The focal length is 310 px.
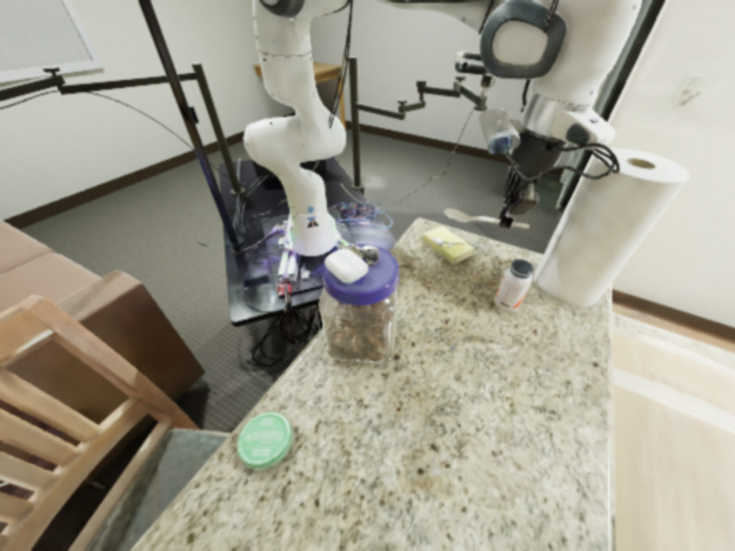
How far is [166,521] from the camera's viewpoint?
15.40 inches

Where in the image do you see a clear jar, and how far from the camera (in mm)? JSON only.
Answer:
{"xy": [348, 323], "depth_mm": 460}

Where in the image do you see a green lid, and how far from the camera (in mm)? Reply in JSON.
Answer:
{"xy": [266, 437], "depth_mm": 440}

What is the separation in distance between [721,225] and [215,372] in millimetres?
2604

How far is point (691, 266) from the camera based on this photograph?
154.8 cm

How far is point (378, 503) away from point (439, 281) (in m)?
0.426

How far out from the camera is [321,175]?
5.211ft

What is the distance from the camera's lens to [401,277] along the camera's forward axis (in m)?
0.693

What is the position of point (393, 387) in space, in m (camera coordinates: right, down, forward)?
(0.045, 0.182, 0.503)

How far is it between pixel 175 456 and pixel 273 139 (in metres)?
0.774

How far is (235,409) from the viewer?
1.477 m

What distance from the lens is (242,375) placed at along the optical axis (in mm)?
1605

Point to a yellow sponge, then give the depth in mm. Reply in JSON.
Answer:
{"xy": [452, 252], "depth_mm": 720}

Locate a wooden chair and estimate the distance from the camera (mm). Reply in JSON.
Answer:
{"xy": [178, 456], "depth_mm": 750}

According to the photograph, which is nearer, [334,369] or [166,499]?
[334,369]

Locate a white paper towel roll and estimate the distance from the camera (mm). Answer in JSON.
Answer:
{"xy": [592, 259], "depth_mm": 538}

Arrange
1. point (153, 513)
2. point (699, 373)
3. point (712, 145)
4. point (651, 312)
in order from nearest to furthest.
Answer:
point (699, 373) < point (153, 513) < point (712, 145) < point (651, 312)

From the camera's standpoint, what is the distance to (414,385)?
50.5 centimetres

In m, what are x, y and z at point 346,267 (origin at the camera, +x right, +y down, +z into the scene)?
(-0.026, -0.011, 0.426)

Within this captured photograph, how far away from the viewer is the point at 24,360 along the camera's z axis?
91.0 cm

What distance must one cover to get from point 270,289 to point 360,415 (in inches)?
24.39

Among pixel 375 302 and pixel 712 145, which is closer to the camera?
pixel 375 302
